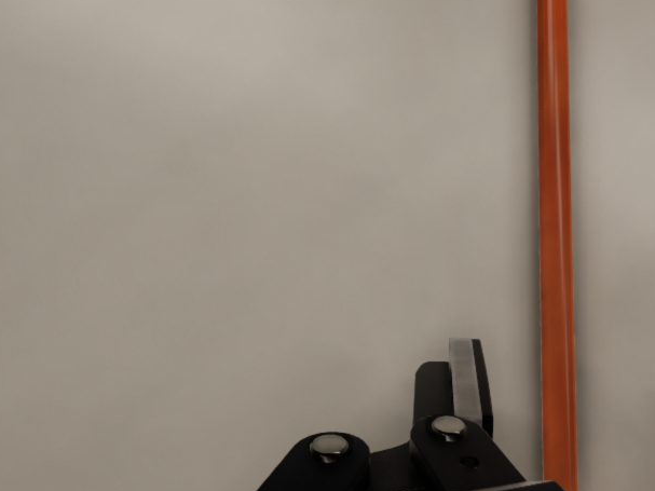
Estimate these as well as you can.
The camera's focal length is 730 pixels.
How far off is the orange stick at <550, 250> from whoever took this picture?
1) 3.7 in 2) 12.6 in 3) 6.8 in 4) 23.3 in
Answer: 3)
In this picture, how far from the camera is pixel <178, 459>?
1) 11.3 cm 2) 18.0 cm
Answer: 2)
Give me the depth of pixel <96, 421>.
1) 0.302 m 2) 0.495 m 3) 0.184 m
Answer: 3)
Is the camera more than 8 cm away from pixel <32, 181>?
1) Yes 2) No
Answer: 1)
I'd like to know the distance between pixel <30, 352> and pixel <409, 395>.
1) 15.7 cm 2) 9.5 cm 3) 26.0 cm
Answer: 2)
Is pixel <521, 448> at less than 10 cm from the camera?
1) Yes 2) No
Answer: 2)
